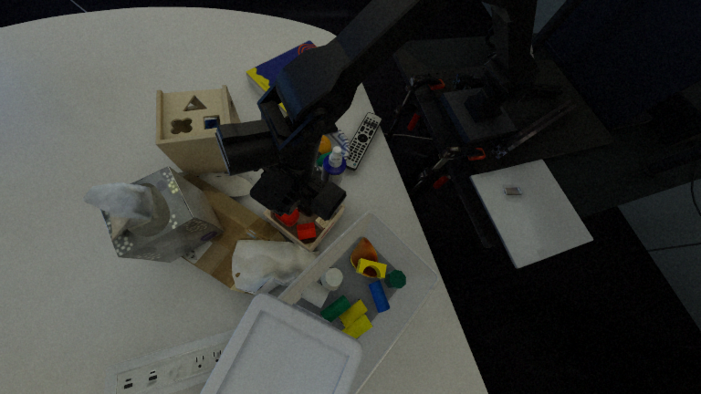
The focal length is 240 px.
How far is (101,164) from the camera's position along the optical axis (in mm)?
571

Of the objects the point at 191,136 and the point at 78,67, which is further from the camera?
the point at 78,67

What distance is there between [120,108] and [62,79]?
0.588 feet

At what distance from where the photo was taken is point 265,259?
485 millimetres

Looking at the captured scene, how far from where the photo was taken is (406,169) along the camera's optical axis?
1.601 metres

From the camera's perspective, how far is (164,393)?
17.04 inches

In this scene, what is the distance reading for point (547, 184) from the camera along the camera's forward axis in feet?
1.834

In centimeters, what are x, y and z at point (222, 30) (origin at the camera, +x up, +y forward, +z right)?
(55.0, 79.6, -42.4)

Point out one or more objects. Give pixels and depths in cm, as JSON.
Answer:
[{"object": "white rectangular panel", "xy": [528, 196], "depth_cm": 53.8}, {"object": "tissue box", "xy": [185, 215], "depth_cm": 38.3}]

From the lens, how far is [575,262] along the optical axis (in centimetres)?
153.0

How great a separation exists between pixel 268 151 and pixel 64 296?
543 millimetres

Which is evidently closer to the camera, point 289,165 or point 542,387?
point 289,165

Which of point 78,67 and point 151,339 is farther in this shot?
point 78,67

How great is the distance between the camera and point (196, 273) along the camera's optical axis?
1.689 feet

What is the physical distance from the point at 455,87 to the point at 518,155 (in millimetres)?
230

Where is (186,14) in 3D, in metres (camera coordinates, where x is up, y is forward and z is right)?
(0.607, 0.800, -0.544)

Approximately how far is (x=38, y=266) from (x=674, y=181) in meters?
1.497

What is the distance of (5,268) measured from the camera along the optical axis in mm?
467
